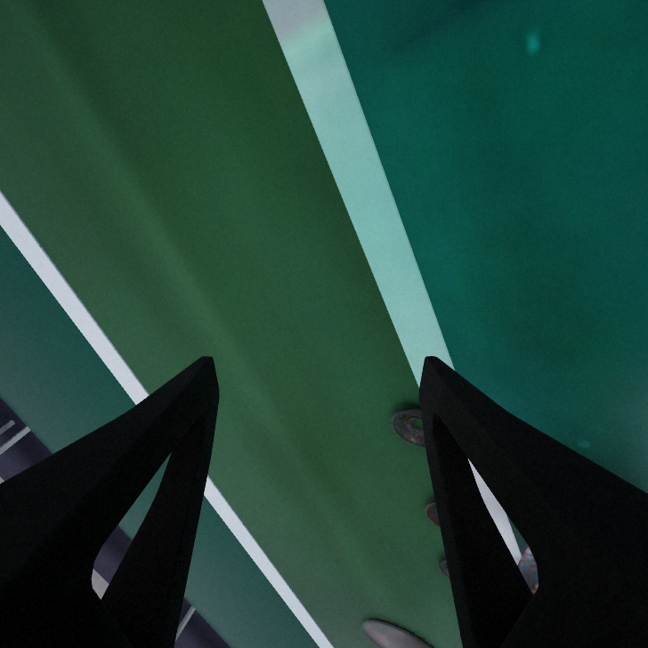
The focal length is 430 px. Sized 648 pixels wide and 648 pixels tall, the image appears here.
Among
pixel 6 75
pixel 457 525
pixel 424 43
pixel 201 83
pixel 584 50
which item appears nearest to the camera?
pixel 457 525

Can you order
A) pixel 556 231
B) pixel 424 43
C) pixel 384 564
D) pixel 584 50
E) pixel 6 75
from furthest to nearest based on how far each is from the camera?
pixel 384 564
pixel 6 75
pixel 556 231
pixel 424 43
pixel 584 50

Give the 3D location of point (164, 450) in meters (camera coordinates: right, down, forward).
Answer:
(-0.030, 0.024, 0.081)

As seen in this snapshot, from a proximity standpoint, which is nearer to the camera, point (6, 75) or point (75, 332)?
point (6, 75)

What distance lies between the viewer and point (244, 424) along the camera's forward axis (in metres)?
0.452

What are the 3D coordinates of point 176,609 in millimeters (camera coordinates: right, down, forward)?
(-31, 59, 90)

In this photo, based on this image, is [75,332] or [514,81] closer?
[514,81]

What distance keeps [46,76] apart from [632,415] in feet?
1.467

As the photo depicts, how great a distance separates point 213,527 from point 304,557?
163 mm

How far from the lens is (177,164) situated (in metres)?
0.299

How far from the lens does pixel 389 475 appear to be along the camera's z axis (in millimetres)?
395

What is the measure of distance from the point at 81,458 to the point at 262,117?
235 mm

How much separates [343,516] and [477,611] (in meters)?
0.418

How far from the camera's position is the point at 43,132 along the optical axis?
1.106 feet

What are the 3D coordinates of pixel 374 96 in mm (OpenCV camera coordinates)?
(26, -116, 219)

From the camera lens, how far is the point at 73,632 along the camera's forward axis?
0.055 metres

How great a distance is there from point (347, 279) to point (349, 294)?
0.039 ft

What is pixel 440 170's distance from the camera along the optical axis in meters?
0.226

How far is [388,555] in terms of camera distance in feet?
1.568

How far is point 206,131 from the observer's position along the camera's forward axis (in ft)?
0.899

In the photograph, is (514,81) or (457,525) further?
(514,81)

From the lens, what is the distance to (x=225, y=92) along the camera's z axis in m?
0.254

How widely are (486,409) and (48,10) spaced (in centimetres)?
35.5
